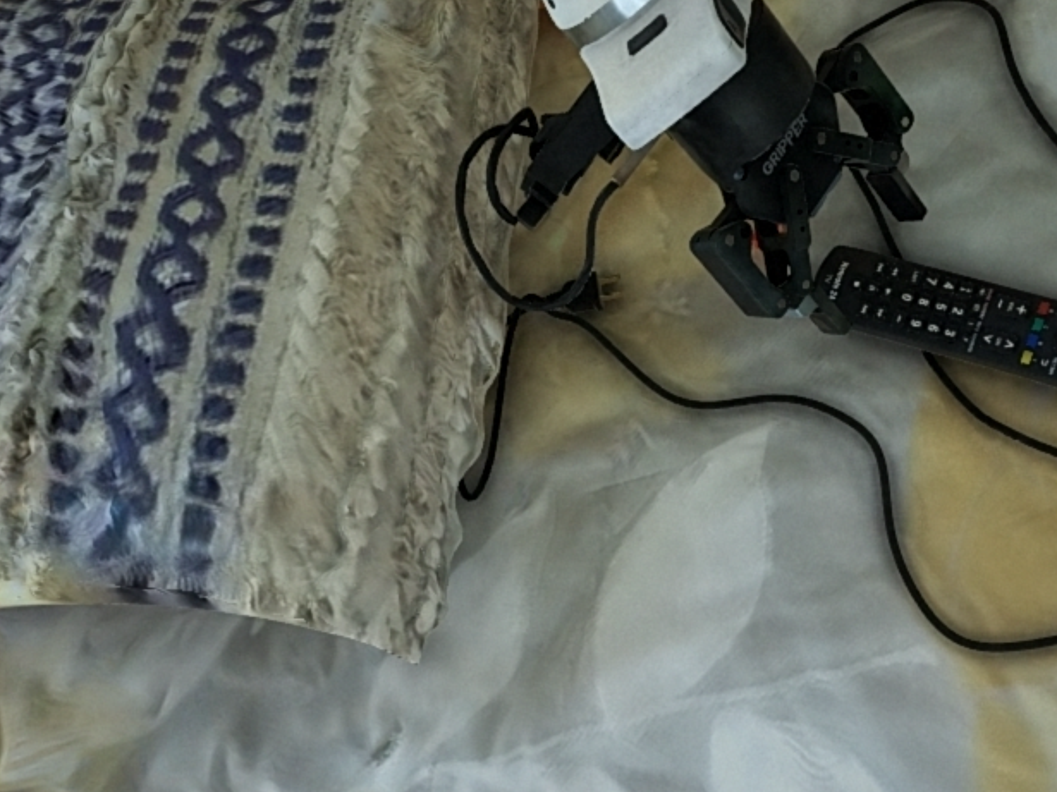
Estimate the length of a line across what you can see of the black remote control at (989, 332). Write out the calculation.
True span ≈ 5.2 cm
Edges: (981, 365), (1002, 285)
Span in pixels = √((1002 − 981)² + (365 − 285)²) = 83 px
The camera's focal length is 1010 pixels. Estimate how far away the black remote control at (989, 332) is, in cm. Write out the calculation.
Depth = focal length × true span ÷ span in pixels = 1010 × 5.2 ÷ 83 = 63.3 cm
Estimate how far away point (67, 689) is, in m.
0.680
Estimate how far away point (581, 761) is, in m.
0.613
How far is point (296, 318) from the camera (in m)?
0.574
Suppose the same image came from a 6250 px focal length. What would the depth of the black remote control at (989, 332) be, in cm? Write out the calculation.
Depth = focal length × true span ÷ span in pixels = 6250 × 5.2 ÷ 83 = 391.6 cm
